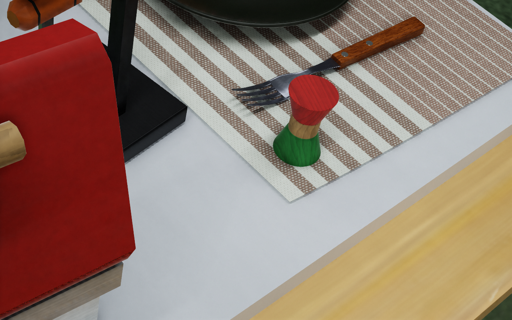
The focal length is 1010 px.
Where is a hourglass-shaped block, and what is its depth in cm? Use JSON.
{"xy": [311, 97], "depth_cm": 69.2}
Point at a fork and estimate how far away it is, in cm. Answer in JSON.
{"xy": [356, 49], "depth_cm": 81.0}
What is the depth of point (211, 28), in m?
0.812
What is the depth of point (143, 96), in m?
0.725
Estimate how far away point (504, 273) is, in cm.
72.2
